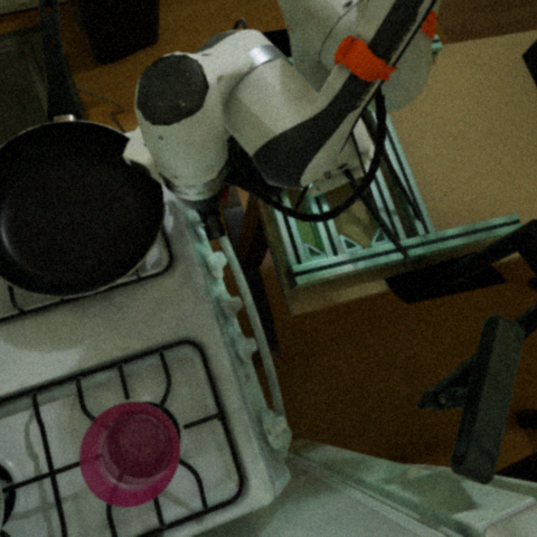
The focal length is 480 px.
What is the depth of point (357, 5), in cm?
60.5
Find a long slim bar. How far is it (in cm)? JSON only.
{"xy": [267, 360], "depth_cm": 86.2}
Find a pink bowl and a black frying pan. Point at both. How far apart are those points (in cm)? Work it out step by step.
Pink bowl: pixel (128, 467), depth ≈ 61.6 cm
Black frying pan: pixel (35, 199), depth ≈ 70.6 cm
Offset in the image plane ≈ 39.0 cm
Depth offset = 70.6 - 61.6 = 9.0 cm
Total distance = √(offset in the image plane² + depth offset²) = √(39.0² + 9.0²) = 40.0 cm
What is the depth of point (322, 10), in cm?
62.1
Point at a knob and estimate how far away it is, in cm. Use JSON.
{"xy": [229, 305], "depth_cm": 76.2}
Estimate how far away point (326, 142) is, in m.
0.466
